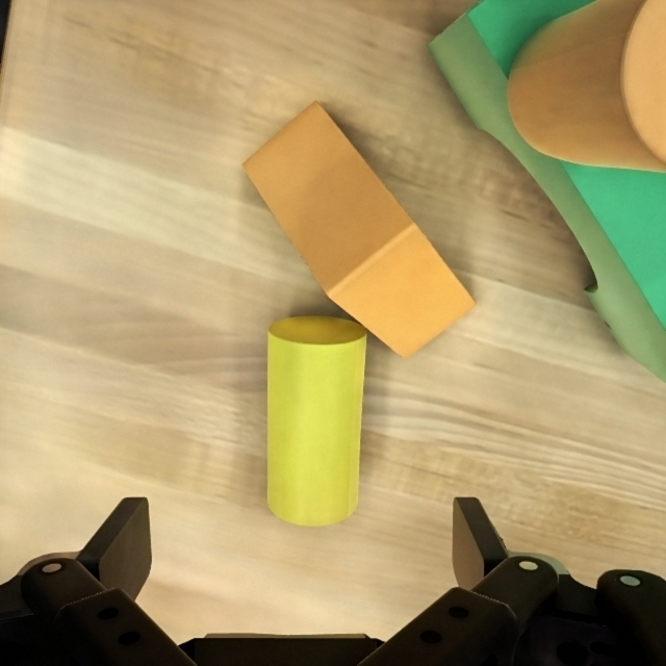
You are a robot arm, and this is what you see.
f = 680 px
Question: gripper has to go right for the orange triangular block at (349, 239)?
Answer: Yes

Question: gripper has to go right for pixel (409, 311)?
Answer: Yes

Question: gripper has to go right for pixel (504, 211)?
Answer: Yes

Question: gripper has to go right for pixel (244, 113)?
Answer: No

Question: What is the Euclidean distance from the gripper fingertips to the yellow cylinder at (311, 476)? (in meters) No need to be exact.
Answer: About 0.06 meters

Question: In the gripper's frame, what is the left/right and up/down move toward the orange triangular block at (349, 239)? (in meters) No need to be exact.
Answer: 0.01 meters right; 0.08 meters up

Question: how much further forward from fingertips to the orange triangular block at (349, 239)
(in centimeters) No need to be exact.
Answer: About 4 centimeters

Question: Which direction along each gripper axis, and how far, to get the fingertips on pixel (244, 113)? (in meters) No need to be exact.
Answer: 0.03 meters left; 0.13 meters up; 0.08 meters forward

